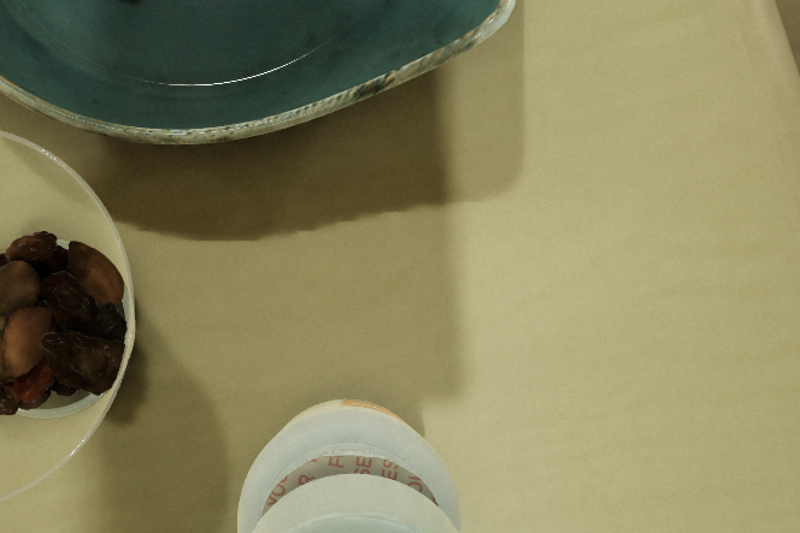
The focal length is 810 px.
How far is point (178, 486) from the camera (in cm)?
24.5
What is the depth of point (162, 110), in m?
0.236
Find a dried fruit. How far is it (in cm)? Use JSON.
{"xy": [77, 367], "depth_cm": 23.1}
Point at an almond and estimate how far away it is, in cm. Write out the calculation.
Location: (29, 336)
Edge pixels: (9, 374), (42, 302)
Size in pixels = sqrt((42 - 9)^2 + (374 - 302)^2) = 79 px
True size: about 2.2 cm
Depth = focal length * true size / size in pixels = 810 * 2.2 / 79 = 22.6 cm
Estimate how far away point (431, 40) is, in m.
0.209
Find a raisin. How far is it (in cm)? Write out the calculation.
Location: (74, 303)
Edge pixels: (56, 273), (82, 322)
Size in pixels = sqrt((82 - 56)^2 + (322 - 273)^2) = 55 px
True size: about 1.6 cm
Depth = focal length * true size / size in pixels = 810 * 1.6 / 55 = 23.6 cm
